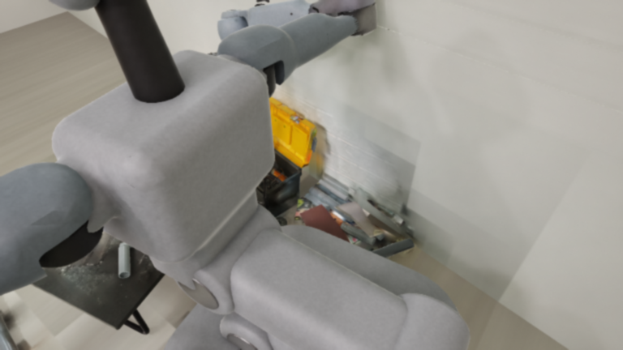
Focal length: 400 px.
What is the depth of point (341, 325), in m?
0.672
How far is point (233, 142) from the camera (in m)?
0.600
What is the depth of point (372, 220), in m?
1.428
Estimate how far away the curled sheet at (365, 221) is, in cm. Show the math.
Physical size ≈ 17.5 cm
Endpoints: (344, 203), (380, 234)
Apparent size = √((380 − 344)² + (234 − 203)²) = 48 px
Depth = focal length × physical size ÷ apparent size = 400 × 17.5 ÷ 48 = 145.8 cm
